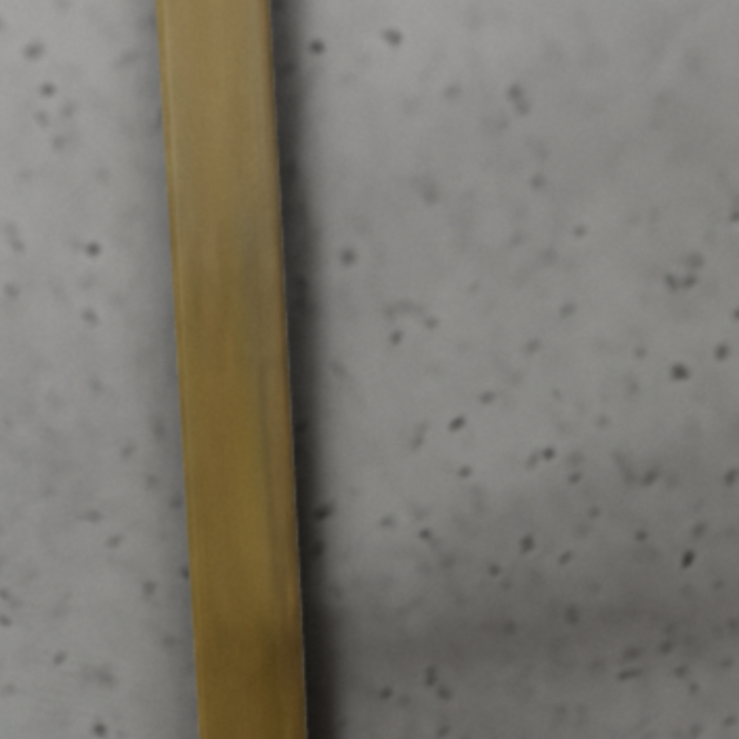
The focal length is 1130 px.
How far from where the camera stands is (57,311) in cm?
15.4

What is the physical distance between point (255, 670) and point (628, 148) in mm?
88

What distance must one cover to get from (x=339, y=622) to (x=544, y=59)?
0.276ft

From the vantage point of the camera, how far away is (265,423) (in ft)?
0.499

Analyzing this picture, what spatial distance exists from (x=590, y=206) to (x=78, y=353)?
73 mm

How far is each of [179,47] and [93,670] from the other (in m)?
0.091

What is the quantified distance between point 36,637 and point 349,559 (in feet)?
0.160

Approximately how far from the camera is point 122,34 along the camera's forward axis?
0.146 meters

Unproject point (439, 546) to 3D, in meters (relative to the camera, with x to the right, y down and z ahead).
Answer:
(0.010, 0.026, 0.167)

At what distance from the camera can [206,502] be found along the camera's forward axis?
15.4 cm

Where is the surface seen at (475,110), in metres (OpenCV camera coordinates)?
(0.014, -0.034, 0.153)

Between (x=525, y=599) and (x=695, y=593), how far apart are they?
0.025 meters

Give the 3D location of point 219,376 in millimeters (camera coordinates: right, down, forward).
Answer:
(-20, 1, 150)

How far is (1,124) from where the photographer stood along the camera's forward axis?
0.483 feet

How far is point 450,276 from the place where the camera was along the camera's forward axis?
158 mm

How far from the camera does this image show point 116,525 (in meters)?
0.162

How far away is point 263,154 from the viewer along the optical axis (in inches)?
5.67

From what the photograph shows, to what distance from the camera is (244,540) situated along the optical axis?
0.156 metres
